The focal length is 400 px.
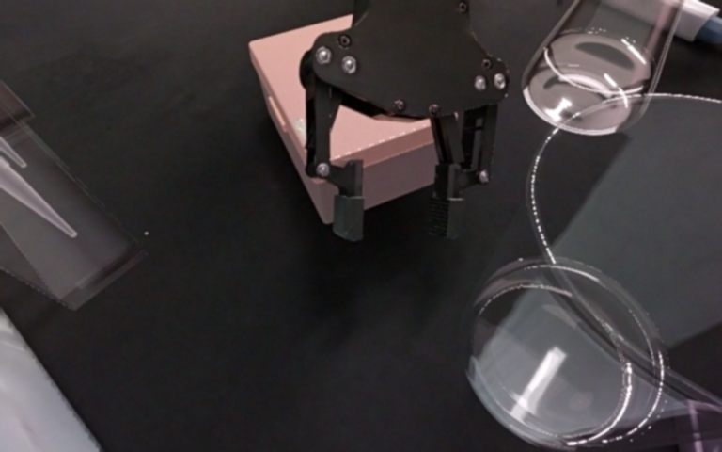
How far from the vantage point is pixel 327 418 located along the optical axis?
18.2 cm

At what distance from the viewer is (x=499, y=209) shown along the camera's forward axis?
243 mm

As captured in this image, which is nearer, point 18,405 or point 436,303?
point 18,405

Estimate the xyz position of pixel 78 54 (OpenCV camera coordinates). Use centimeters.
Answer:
(-24.0, -14.6, 33.7)

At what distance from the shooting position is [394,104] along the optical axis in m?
0.160

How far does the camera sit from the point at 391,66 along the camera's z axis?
6.21 inches

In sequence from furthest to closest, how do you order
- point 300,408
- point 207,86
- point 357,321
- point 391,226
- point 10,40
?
1. point 10,40
2. point 207,86
3. point 391,226
4. point 357,321
5. point 300,408

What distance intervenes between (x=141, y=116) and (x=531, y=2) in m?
0.354

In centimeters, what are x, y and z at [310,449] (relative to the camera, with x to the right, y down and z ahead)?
(-2.2, 9.8, 17.5)

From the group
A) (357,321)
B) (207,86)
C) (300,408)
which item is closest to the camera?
(300,408)

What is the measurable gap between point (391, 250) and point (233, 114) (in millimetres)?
161

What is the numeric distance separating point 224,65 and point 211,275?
192mm

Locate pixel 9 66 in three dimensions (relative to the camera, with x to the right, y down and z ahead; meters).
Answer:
(-0.291, -0.132, 0.330)

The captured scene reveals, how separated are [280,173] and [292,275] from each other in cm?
7.5

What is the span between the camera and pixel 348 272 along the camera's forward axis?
0.222m

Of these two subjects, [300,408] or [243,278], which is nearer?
[300,408]

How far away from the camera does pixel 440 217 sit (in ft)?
0.613

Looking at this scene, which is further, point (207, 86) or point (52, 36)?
point (52, 36)

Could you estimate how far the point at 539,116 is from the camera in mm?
288

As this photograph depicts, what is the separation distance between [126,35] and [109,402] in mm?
313

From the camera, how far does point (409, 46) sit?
0.522 ft

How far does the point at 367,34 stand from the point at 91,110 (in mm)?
251

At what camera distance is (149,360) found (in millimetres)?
197
